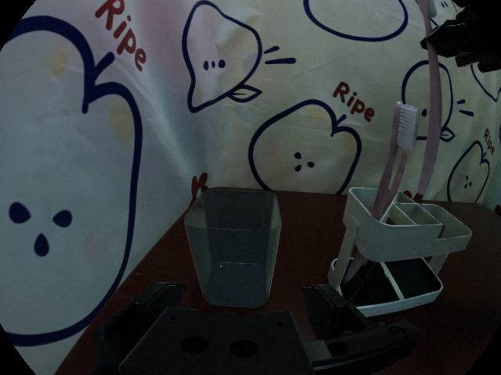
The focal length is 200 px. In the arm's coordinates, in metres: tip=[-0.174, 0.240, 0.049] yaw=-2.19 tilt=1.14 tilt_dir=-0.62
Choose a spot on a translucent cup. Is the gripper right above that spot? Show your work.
Translucent cup: at (246, 230)
Where the gripper would land: (242, 333)
Offset right in the image ≈ 0.003 m
Offset up in the image ≈ 0.025 m
Image right, in the arm's axes = (cos(yaw), sin(yaw)) = (cos(-2.19), sin(-2.19)) = (-0.580, -0.814)
Image up, in the arm's axes = (-sin(yaw), cos(yaw)) = (0.814, -0.580)
Move = offset right × image right + offset up × image up = 0.003 × (-0.580, -0.814) + 0.025 × (0.814, -0.580) = (0.019, -0.017) m
New position = tip + move = (-0.174, 0.240) + (0.019, -0.017) = (-0.155, 0.223) m
Distance to move = √(0.019² + (-0.017)²) = 0.025 m
Lined up (within 0.02 m)? 0.025 ≥ 0.02, so no
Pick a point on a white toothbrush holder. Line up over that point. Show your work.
White toothbrush holder: at (406, 272)
Where the gripper would land: (242, 333)
Offset right in the image ≈ 0.209 m
Offset up in the image ≈ 0.042 m
Image right, in the arm's axes = (cos(yaw), sin(yaw)) = (cos(-2.19), sin(-2.19)) = (-0.580, -0.814)
Image up, in the arm's axes = (-sin(yaw), cos(yaw)) = (0.814, -0.580)
Move = offset right × image right + offset up × image up = 0.209 × (-0.580, -0.814) + 0.042 × (0.814, -0.580) = (-0.087, -0.194) m
New position = tip + move = (-0.174, 0.240) + (-0.087, -0.194) = (-0.261, 0.046) m
Distance to move = √((-0.087)² + (-0.194)²) = 0.213 m
Lined up to begin with (within 0.02 m)? 0.213 ≥ 0.02, so no
